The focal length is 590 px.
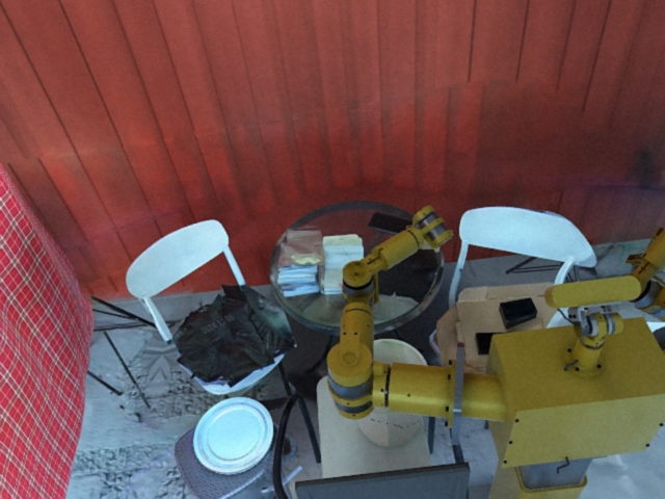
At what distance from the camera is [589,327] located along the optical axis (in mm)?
1039

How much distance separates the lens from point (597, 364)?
1123mm

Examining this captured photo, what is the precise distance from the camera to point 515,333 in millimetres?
1195

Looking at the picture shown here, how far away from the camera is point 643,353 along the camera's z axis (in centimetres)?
113.7

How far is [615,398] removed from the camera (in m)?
1.080

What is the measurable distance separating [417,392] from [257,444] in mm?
824

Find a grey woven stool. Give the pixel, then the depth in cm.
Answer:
[188, 465], 182.9 cm

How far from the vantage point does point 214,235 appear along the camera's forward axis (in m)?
2.156

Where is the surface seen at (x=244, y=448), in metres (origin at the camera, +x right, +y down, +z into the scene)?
(-0.272, 0.617, 1.837)

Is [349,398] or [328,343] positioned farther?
[328,343]

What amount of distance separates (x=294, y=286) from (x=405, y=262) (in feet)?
1.243

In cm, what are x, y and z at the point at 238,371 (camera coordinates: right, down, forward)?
(-32.4, 42.1, 204.2)

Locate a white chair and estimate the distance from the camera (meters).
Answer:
[550,241], 2.023 meters

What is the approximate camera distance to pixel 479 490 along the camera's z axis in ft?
6.939

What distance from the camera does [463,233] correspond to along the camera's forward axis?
2059 mm

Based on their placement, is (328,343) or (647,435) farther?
(328,343)

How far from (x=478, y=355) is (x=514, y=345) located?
0.709 m

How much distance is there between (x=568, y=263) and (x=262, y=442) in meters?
1.161

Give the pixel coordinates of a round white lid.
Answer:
[220, 448]

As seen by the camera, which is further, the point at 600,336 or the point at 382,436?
the point at 382,436
